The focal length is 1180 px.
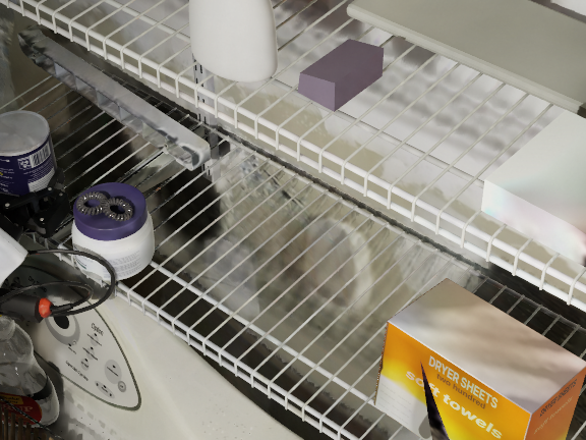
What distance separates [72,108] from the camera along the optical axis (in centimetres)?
195.5

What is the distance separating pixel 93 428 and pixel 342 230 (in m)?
0.452

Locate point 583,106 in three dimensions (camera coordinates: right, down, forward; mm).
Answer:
(260, -102, 1069)

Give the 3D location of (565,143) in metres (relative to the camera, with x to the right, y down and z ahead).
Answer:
(0.228, -0.064, 0.999)

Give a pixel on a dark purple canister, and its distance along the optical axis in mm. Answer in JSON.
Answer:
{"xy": [19, 144], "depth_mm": 1447}

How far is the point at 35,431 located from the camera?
1.575m

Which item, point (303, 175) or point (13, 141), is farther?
point (303, 175)

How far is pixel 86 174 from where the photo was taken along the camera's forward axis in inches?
80.84

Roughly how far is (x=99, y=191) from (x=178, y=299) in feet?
2.183

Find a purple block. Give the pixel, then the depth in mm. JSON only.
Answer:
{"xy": [324, 83], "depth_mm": 1077}

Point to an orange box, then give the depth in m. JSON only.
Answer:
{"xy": [480, 387], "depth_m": 1.165}

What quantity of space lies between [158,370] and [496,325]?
56.9cm

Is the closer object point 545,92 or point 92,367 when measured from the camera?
point 545,92

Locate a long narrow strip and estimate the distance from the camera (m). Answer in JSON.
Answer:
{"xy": [61, 59], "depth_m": 1.745}

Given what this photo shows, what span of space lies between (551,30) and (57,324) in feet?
2.879

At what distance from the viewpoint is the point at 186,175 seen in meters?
1.844

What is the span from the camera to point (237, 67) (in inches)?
43.75

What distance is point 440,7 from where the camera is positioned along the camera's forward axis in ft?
3.877

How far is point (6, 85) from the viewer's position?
81.05 inches

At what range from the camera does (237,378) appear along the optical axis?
2.121 m

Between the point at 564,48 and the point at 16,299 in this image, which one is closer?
the point at 564,48

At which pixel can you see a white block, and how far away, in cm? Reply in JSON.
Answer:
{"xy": [558, 196], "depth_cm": 95.1}
